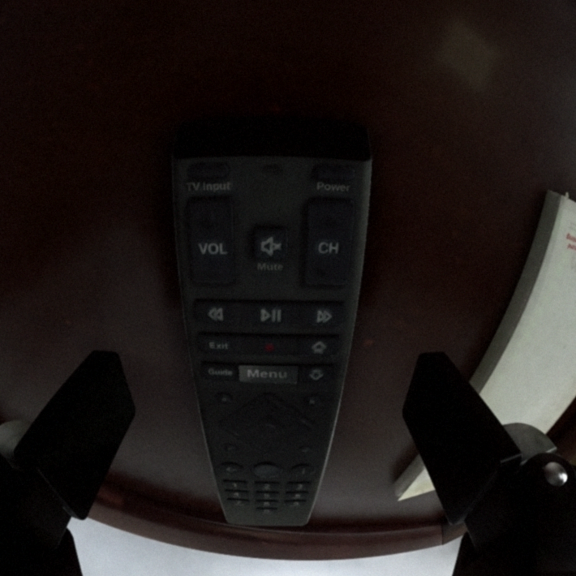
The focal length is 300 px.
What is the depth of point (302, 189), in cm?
5.8
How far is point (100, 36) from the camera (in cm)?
5.0
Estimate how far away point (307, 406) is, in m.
0.08
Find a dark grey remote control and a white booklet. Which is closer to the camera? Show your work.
Dark grey remote control: at (304, 187), depth ≈ 5.8 cm
White booklet: at (543, 307), depth ≈ 8.3 cm
Depths: 5.8 < 8.3
Answer: dark grey remote control
